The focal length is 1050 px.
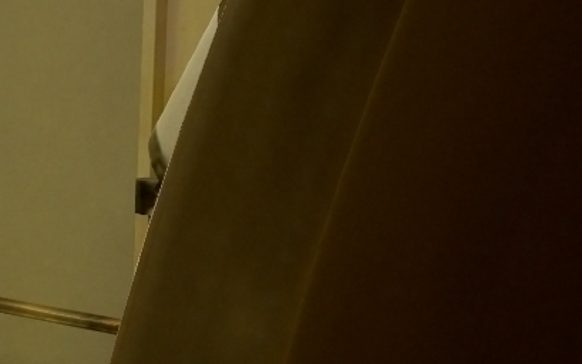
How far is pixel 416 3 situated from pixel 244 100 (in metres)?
0.020

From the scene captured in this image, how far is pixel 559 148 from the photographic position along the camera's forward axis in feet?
0.427

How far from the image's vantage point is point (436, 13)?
0.069 m

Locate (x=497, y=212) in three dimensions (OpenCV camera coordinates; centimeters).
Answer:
(2.4, 0.4, 12.2)

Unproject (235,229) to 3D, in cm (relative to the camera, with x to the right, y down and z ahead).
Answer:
(-0.2, 0.2, 4.1)

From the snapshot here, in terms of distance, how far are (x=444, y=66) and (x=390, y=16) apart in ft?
0.136

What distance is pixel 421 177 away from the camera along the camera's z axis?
3.63 inches

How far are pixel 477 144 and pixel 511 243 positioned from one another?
25 mm

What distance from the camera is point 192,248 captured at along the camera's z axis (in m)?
0.041

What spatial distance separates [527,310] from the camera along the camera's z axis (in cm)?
13.7

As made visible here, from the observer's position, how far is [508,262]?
129 millimetres

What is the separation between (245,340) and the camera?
4.1 centimetres

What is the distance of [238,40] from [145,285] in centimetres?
1.0

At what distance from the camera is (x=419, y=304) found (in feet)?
0.352

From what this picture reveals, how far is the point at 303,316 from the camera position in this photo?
0.184 feet

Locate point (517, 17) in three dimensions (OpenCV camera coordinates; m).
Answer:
(0.021, -0.016, 0.100)
